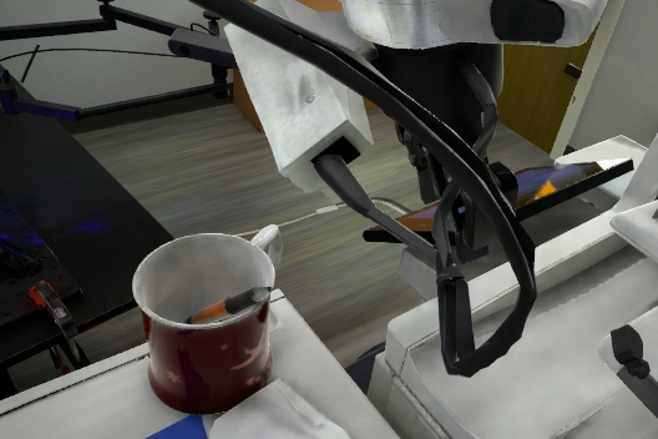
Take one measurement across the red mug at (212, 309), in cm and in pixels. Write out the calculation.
Actual size ≈ 12.9 cm
Edge pixels: (203, 233), (225, 411)
Size in pixels = √((225 − 203)² + (411 − 233)²) = 179 px
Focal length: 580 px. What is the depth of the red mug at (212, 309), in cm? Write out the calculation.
Distance = focal length × actual size ÷ size in pixels = 580 × 12.9 ÷ 179 = 41.8 cm
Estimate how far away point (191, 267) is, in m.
0.438
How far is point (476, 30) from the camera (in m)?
0.260
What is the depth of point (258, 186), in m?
2.275
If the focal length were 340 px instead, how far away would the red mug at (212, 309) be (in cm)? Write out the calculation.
Distance = focal length × actual size ÷ size in pixels = 340 × 12.9 ÷ 179 = 24.5 cm
